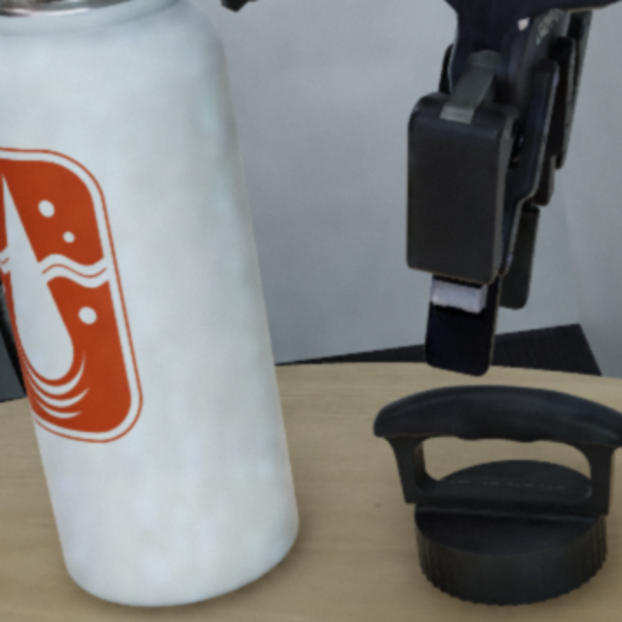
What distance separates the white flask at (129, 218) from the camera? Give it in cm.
54.4 centimetres.
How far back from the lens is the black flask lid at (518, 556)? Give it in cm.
56.7 centimetres.
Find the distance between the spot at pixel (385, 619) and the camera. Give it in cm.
57.9 centimetres.
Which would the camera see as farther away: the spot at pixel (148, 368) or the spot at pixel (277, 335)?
The spot at pixel (277, 335).
